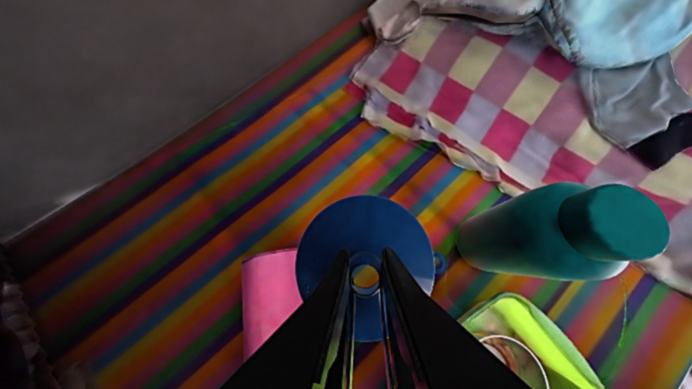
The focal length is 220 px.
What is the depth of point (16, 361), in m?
0.315
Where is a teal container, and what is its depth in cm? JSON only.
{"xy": [517, 248], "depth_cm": 23.2}
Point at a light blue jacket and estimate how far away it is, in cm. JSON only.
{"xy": [610, 0], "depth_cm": 33.5}
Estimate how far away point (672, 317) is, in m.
0.357
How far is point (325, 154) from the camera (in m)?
0.470
